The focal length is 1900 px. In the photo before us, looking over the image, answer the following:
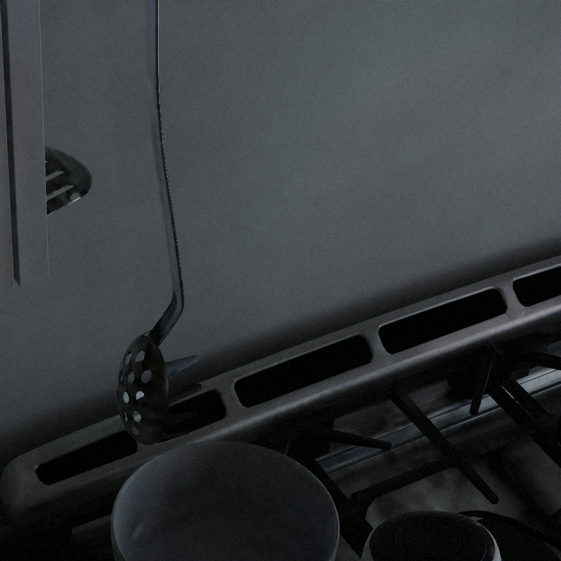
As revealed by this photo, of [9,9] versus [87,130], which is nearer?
[9,9]

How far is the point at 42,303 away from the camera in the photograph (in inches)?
61.03

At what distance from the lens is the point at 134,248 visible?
156.9 centimetres

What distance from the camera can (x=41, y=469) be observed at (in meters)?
1.584

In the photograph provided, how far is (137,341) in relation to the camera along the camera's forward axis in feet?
3.866

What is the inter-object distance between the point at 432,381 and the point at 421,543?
686 millimetres

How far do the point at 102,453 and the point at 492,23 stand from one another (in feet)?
1.628

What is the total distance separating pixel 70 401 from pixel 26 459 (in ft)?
0.244

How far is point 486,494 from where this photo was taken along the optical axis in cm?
160.7

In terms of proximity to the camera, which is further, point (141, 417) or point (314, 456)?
point (314, 456)

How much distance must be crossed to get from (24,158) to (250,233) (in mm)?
615

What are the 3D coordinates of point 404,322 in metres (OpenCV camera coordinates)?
(0.113, 0.039, 1.732)

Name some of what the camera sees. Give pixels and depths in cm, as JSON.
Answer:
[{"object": "slotted spatula", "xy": [59, 162], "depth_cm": 133.6}]

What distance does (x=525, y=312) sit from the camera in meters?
1.780

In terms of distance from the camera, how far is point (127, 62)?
1451mm

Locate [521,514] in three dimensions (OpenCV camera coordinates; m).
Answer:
(0.215, 0.208, 1.694)

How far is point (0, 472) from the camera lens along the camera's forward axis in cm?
164.0

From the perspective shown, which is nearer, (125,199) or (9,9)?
(9,9)
